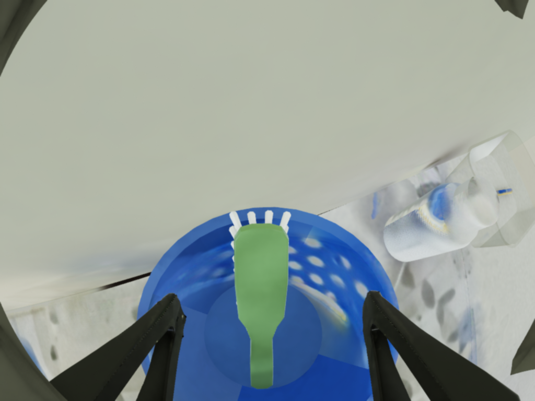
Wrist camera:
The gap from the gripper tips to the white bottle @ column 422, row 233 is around one hundred thirteen millimetres.
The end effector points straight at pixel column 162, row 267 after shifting fifty-six millimetres left and zero millimetres up.
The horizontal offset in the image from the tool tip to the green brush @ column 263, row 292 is four millimetres left.
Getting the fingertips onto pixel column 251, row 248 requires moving nine millimetres left, seventeen millimetres up and nineteen millimetres forward.
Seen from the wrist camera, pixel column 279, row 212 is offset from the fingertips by three millimetres right.
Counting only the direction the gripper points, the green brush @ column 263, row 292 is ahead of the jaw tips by sixteen millimetres.
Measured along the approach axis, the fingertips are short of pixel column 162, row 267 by twenty millimetres.
